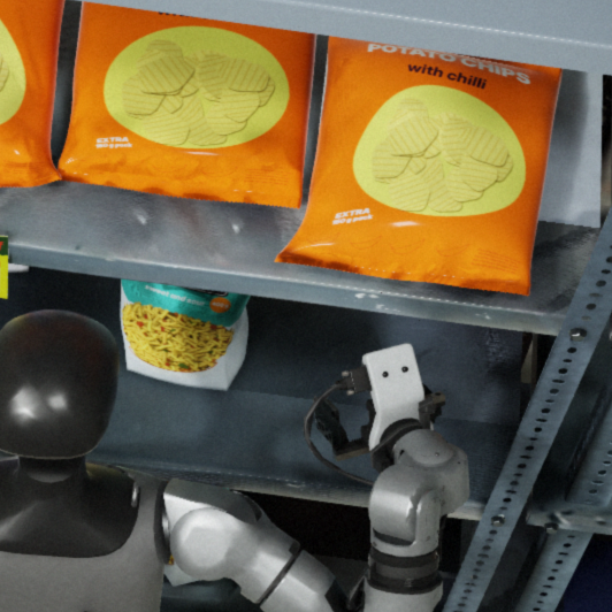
Prompt: Report the depth value at the spot at pixel <426, 0>.
(1) 1.57 m (2) 1.08 m
Response: (1) 1.57 m

Prompt: distance the spot at pixel <426, 0> and the grey steel rack at pixel <576, 307>
(1) 0.41 m (2) 0.86 m
Response: (1) 0.41 m

Prompt: What's the distance to the grey steel rack at pixel <576, 307> from the camera position?
(1) 0.51 m (2) 0.98 m (3) 1.87 m
Response: (3) 1.87 m

Prompt: Distance of the spot at pixel <440, 568> from the lens?
(1) 2.59 m (2) 1.58 m
Response: (1) 2.59 m

